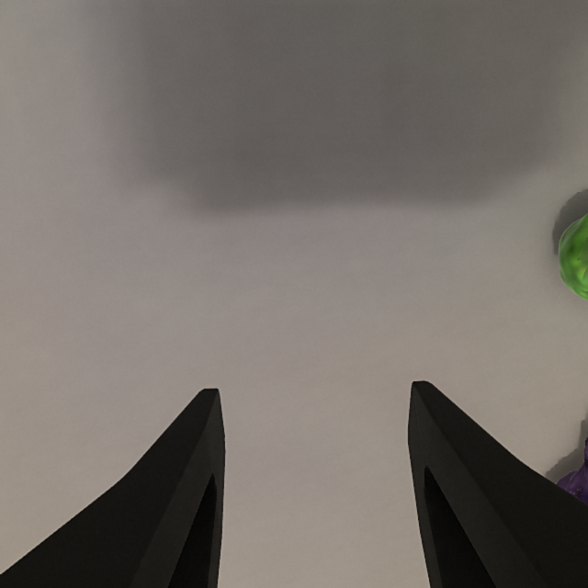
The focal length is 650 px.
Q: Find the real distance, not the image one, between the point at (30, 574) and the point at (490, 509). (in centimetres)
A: 4.8 cm
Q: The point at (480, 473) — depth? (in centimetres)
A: 7.8 cm
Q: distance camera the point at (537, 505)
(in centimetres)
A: 7.1 cm
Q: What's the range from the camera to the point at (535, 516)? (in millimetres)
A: 68 mm
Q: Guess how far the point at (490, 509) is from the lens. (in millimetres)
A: 72 mm
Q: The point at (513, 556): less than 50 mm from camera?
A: No
